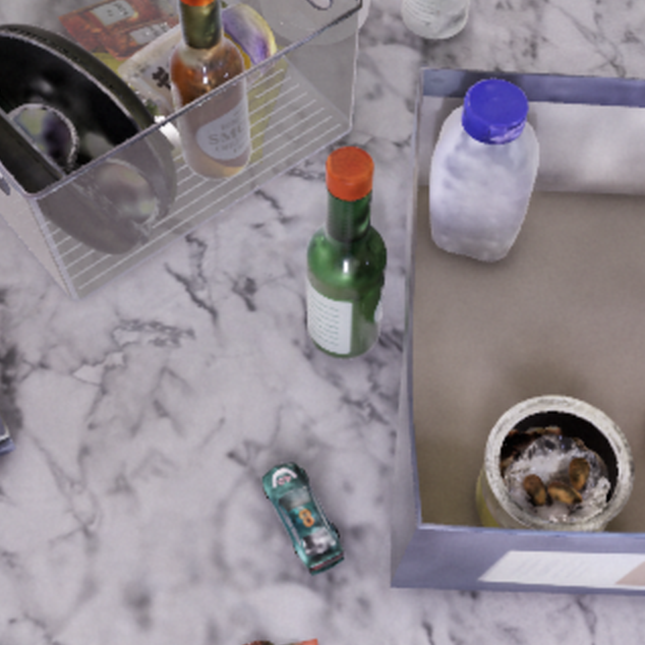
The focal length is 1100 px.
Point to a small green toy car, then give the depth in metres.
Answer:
(304,525), 0.650 metres

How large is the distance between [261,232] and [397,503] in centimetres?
24.3

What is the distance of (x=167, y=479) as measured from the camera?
2.255ft

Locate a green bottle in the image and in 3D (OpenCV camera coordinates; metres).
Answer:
(344, 316), at (0.014, -0.004, 0.677)

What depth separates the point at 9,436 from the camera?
26.87 inches

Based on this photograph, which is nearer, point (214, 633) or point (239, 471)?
point (214, 633)

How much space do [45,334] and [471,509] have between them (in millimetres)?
302

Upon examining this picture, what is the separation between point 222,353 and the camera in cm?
73.3

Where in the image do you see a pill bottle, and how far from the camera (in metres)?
[424,13], 0.855 metres

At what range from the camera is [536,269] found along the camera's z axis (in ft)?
2.50

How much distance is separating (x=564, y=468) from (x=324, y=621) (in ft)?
0.55

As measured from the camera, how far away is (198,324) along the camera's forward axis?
2.442 ft

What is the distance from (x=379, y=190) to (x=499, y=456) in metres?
0.24

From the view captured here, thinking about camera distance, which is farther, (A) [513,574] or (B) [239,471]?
(B) [239,471]

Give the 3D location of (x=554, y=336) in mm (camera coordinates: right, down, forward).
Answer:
(158, 10, 735)

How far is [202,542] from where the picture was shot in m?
0.67

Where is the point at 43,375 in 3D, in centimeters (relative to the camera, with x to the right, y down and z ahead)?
(-17.9, 3.5, 72.5)

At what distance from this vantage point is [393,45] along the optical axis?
2.872 feet

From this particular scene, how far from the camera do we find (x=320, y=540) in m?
0.65

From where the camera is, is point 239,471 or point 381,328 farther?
point 381,328
